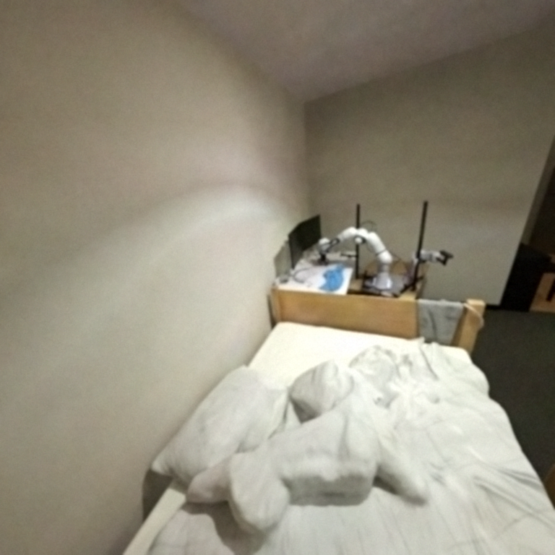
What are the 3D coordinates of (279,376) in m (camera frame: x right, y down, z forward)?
(0.013, 0.719, 1.549)

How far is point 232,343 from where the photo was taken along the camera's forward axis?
1686 mm

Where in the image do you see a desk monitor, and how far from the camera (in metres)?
(295, 242), 2.287 metres

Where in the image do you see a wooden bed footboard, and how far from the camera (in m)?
(350, 316), 1.898 m

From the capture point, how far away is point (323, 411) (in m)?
1.06

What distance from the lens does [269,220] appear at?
216.0cm

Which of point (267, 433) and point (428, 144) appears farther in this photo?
point (428, 144)

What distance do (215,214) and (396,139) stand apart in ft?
8.47

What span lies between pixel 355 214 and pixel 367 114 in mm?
1212

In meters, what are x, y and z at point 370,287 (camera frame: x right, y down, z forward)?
(1.034, 0.109, 2.381)

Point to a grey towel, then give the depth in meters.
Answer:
(437, 321), 1.591 meters

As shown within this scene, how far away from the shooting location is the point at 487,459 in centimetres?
94.0

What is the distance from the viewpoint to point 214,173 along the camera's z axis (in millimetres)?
1400

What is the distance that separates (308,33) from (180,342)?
2.24 m

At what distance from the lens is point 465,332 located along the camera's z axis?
156.4 cm

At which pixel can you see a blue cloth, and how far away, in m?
(332, 277), 2.188 m

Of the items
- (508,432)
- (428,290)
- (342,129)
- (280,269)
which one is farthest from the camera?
(428,290)

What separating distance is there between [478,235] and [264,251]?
2748 mm

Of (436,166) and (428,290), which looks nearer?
(436,166)

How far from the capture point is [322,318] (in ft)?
6.63

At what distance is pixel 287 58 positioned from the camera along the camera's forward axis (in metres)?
1.77
